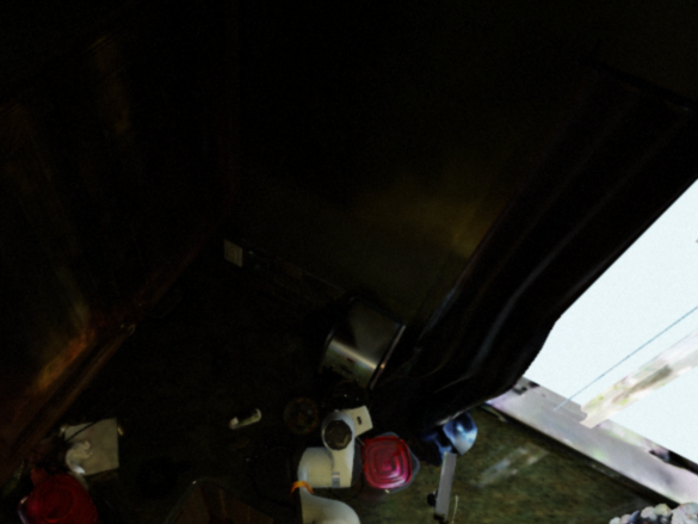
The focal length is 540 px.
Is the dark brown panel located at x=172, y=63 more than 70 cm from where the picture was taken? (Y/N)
Y
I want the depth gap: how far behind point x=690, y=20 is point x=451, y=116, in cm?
About 30.3 cm further away.
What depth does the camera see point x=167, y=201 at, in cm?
About 119.6 cm from the camera.
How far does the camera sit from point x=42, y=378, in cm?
105.6 cm, roughly.
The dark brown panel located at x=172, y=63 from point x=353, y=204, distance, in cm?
About 60.3 cm, straight-line.
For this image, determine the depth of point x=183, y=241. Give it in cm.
Point x=183, y=241 sits about 136.2 cm away.
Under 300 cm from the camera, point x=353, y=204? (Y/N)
Y
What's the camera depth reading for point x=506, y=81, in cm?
Roughly 100.7 cm from the viewpoint.
